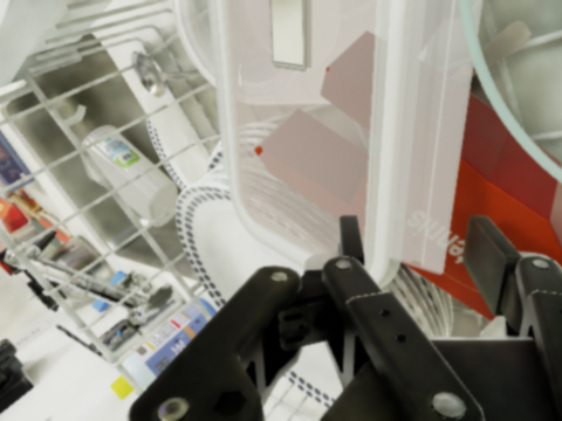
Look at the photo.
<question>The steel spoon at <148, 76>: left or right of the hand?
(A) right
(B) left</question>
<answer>(B)</answer>
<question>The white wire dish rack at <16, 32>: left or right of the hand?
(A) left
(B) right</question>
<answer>(A)</answer>
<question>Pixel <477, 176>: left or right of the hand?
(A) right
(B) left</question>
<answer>(A)</answer>
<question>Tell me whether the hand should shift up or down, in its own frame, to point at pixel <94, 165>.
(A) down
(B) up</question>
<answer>(A)</answer>
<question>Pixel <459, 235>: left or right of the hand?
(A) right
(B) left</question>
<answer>(A)</answer>
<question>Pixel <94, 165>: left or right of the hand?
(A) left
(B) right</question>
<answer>(A)</answer>
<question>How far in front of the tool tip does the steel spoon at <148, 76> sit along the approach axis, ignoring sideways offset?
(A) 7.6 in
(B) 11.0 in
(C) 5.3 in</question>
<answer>(B)</answer>
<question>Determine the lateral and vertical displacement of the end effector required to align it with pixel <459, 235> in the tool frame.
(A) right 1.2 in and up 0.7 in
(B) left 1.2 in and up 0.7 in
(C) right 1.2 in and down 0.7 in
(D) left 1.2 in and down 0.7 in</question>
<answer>(C)</answer>
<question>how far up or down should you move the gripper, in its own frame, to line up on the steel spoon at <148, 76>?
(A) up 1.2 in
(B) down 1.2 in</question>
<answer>(A)</answer>
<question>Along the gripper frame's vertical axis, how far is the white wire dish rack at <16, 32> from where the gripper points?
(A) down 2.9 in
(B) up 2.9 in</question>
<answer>(B)</answer>
